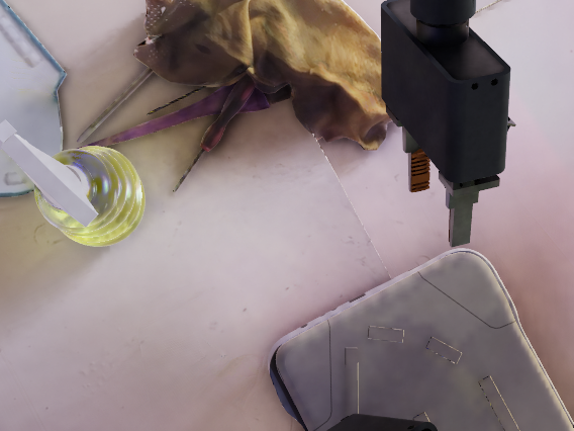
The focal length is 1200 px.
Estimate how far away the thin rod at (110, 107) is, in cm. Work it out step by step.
Actual span ≈ 9.1 cm
Opposite edges: (77, 142), (150, 68)
Apparent span = √((150 − 77)² + (142 − 68)²) = 104 px
Depth = focal length × actual span / apparent span = 1200 × 9.1 / 104 = 105.0 cm
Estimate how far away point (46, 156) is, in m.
0.86
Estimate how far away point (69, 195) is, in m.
0.84
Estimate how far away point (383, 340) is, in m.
0.99
